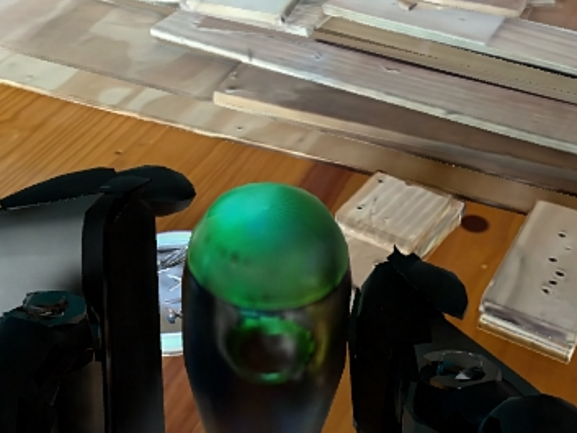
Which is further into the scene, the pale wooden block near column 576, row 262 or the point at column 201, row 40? the point at column 201, row 40
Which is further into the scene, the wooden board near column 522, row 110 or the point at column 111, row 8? the point at column 111, row 8
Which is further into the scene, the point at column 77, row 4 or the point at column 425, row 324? the point at column 77, row 4
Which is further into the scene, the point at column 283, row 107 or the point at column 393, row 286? the point at column 283, row 107
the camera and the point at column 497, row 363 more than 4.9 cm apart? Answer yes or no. yes
